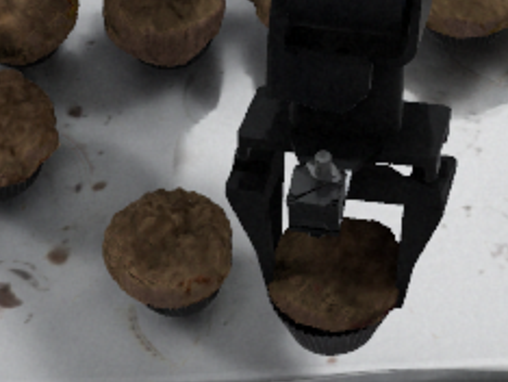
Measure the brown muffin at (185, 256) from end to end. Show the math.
Actual size ≈ 7.6 cm
Edge pixels: (113, 216), (225, 279)
Size in pixels = sqrt((225 - 113)^2 + (279 - 216)^2) = 129 px
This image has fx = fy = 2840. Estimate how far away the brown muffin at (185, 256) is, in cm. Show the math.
Depth = focal length * actual size / size in pixels = 2840 * 7.6 / 129 = 167.3 cm
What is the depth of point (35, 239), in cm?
165.5
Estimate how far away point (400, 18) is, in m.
1.385
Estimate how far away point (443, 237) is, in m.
1.652
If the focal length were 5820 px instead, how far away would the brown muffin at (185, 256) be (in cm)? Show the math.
Depth = focal length * actual size / size in pixels = 5820 * 7.6 / 129 = 342.9 cm
